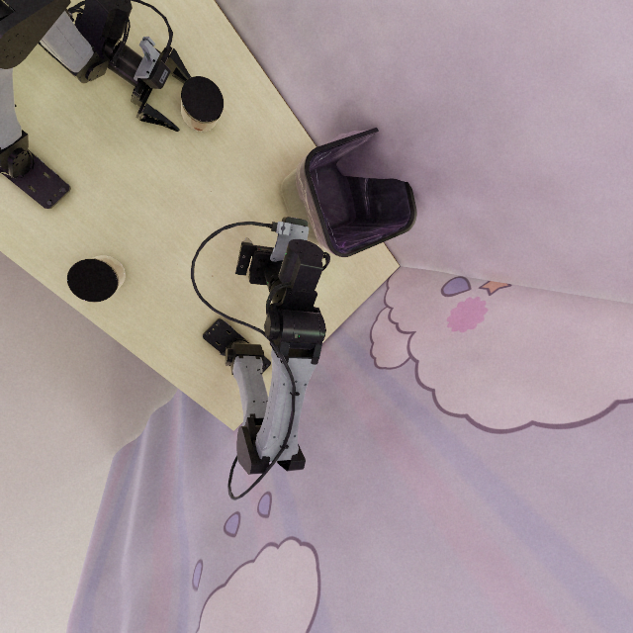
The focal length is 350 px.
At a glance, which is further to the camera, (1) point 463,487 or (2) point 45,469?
(2) point 45,469

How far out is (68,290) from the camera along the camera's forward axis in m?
0.804

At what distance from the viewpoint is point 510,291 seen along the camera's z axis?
0.726 metres

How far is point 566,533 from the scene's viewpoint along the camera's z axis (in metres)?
0.419

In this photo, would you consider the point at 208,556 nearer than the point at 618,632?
No

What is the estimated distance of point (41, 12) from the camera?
423 millimetres

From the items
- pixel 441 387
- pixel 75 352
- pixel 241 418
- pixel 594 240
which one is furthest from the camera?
pixel 75 352

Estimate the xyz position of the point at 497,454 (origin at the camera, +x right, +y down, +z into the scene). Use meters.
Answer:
(0.272, 0.208, 0.533)

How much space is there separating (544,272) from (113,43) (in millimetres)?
901

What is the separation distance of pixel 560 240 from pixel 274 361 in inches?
18.88

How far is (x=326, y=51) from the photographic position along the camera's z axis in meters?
0.619

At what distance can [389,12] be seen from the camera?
0.472m

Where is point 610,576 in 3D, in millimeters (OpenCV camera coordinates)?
(309, 273, 372)

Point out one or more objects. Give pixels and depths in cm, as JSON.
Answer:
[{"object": "purple bin liner", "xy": [366, 220], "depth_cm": 90.9}]

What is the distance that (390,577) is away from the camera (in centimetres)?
51.9

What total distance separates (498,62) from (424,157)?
218 mm

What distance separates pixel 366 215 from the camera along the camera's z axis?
35.88 inches

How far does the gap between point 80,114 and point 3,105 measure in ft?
0.793
